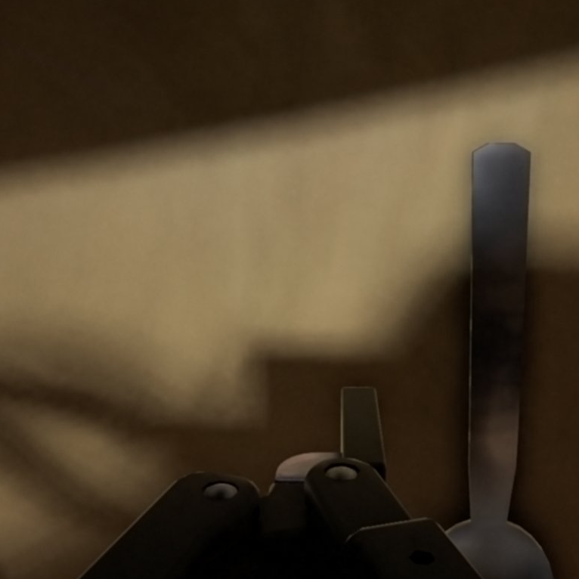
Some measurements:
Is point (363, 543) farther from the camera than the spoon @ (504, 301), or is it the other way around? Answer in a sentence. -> The spoon @ (504, 301) lies farther out.
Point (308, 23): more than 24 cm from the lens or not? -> No.
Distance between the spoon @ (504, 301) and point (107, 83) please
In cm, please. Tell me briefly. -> 10.5 cm or so.
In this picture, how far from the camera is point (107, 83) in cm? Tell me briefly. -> Close to 18.4 cm.
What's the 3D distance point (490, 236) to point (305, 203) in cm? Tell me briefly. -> Just about 4.4 cm.
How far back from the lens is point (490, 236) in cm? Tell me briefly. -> About 17.9 cm.
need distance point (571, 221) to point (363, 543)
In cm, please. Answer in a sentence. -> I get 11.3 cm.
